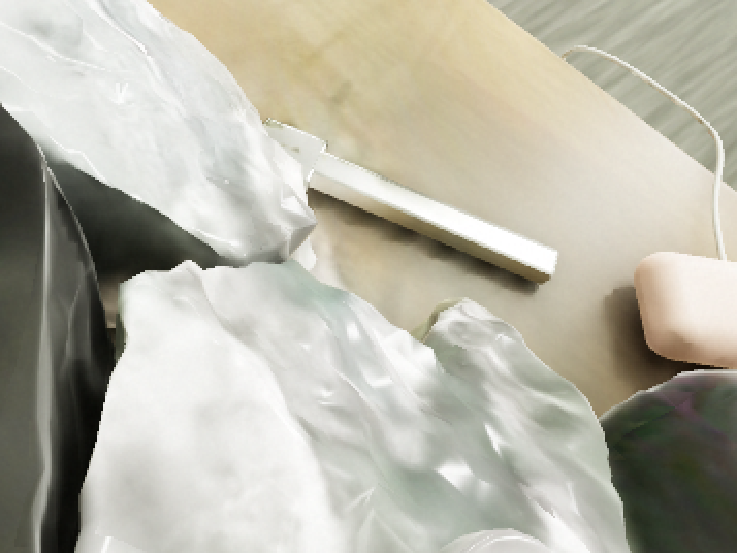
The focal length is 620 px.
Comparing the spot at (275, 58) and the spot at (5, 52), the smaller distance from the camera belongs to the spot at (5, 52).
Comparing the spot at (502, 421) and the spot at (147, 454), the smaller distance from the camera belongs to the spot at (147, 454).
Comparing the spot at (137, 386) and the spot at (669, 388), the smaller distance from the camera belongs to the spot at (137, 386).
